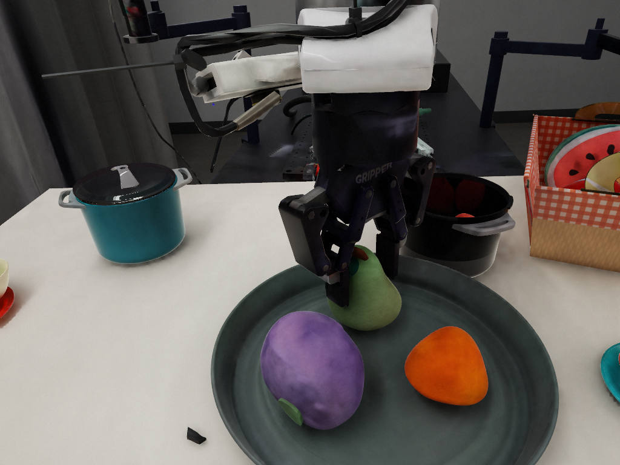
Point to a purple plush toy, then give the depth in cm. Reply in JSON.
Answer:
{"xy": [301, 378], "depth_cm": 26.6}

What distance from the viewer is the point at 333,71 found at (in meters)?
0.20

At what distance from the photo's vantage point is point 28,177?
1.38 m

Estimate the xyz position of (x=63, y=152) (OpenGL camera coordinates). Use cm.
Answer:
(-91.9, 29.9, -159.3)

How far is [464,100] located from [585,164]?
803 mm

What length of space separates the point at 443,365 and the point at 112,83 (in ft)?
6.72

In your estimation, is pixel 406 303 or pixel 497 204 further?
pixel 497 204

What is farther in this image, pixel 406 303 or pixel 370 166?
pixel 406 303

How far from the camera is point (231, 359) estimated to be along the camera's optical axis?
0.34 metres

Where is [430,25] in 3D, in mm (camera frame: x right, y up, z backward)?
(59, 103, -212)

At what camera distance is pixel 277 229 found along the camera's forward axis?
56.3 cm

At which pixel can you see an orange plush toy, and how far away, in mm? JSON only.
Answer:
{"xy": [444, 378], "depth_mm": 287}

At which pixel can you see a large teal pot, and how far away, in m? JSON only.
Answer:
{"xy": [118, 231], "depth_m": 0.470}

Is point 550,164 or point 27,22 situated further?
point 27,22

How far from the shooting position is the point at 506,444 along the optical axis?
0.28 meters

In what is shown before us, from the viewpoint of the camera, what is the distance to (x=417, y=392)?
0.32 metres

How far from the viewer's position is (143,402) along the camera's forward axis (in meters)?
0.33

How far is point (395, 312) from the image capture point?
0.36 m

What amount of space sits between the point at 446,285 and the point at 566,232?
0.15 metres

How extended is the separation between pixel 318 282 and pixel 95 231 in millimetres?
259
